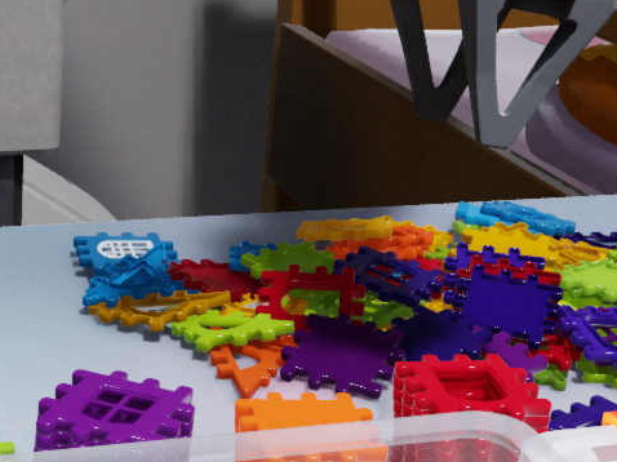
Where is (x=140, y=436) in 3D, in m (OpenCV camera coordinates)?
(-0.062, 0.075, 0.539)

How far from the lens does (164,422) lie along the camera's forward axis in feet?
1.81

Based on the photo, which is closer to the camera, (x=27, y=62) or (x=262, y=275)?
(x=262, y=275)

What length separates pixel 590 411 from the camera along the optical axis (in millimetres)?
669

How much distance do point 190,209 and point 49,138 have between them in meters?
1.22

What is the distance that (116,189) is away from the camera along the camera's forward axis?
7.370 ft

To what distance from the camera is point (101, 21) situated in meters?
2.14

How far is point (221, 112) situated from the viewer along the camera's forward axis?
89.39 inches

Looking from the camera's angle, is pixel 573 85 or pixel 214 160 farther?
pixel 214 160

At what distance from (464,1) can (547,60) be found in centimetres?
4.6

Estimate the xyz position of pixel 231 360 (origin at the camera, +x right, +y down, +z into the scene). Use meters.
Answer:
(-0.036, 0.061, 0.696)

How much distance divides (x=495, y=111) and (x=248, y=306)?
0.20 meters

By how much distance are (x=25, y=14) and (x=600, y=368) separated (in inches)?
20.33

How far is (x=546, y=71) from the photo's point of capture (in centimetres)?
61.7

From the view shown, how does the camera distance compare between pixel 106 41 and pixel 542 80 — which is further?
pixel 106 41

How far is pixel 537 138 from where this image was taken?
127.8 cm

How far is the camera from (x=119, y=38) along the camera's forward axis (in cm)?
216.4
